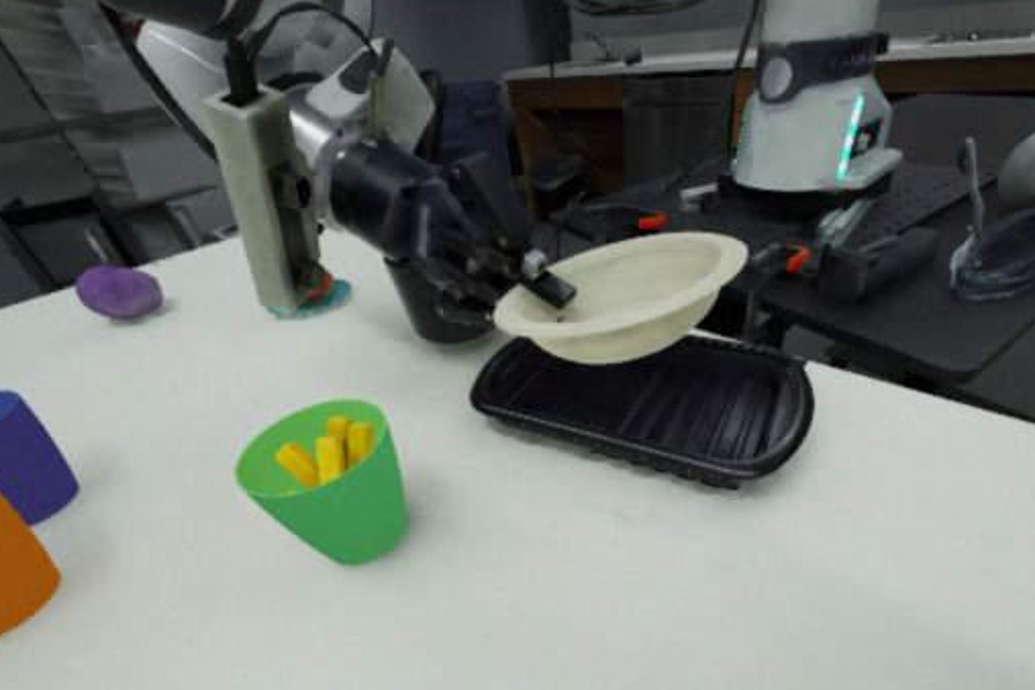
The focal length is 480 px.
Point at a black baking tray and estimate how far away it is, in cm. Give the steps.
Pixel: (744, 413)
Endpoints: (480, 373), (810, 428)
Size in pixels = √((810 - 480)² + (428 - 373)²) = 335 px
Actual size ≈ 25.1 cm
Depth = focal length × actual size / size in pixels = 480 × 25.1 / 335 = 36.0 cm
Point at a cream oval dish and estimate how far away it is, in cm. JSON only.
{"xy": [627, 282], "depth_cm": 36.1}
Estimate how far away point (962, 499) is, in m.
0.292
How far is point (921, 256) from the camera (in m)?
0.480
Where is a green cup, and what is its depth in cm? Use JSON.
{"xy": [356, 507], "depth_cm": 25.7}
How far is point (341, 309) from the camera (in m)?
0.595
